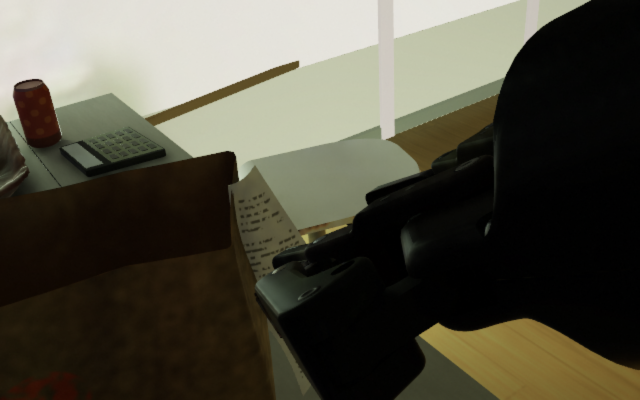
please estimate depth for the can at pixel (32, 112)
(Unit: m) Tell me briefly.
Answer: Estimated at 1.291 m.
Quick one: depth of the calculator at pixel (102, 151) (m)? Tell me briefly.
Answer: I'd say 1.272 m.
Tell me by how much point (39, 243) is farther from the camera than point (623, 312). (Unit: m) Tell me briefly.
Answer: It's 0.268 m farther away.
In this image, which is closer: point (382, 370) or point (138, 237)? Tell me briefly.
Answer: Point (382, 370) is closer to the camera.
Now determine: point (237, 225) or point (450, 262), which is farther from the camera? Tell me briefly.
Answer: Point (237, 225), I'd say.
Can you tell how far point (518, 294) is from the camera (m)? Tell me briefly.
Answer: Its depth is about 0.126 m.
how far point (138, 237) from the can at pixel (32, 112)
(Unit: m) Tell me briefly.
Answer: Straight line: 1.002 m.
